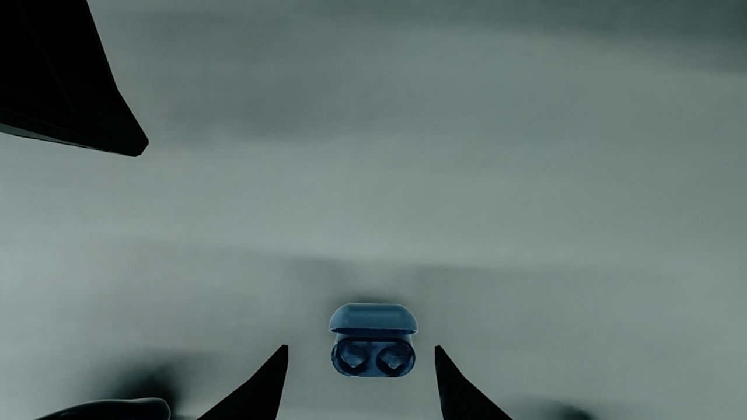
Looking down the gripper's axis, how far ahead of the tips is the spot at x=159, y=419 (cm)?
Roughly 2 centimetres

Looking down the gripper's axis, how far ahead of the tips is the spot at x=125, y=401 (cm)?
Roughly 1 centimetre

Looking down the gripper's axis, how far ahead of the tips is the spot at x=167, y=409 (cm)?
Roughly 3 centimetres

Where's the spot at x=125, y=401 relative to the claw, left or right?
Left

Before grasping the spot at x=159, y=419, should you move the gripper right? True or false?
False

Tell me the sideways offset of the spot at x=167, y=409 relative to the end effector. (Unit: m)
Left: 0.13 metres

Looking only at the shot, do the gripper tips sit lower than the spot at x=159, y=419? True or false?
False

